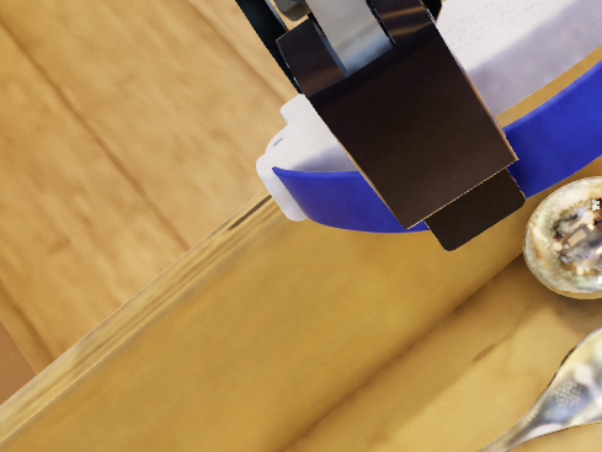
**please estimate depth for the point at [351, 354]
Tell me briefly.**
Estimated at 61.2 centimetres.

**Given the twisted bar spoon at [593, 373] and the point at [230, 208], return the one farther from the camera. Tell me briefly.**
The point at [230, 208].

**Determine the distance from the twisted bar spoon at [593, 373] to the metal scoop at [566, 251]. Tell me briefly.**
About 4.9 centimetres, straight-line.

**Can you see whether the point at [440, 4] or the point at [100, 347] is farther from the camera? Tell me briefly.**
I think the point at [100, 347].

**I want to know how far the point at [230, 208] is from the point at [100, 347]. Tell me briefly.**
About 97.8 centimetres apart.

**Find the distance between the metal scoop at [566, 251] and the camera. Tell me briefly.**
The metal scoop at [566, 251] sits about 61.3 centimetres away.

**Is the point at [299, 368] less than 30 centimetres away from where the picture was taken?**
no

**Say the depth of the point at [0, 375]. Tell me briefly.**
122.9 centimetres from the camera.

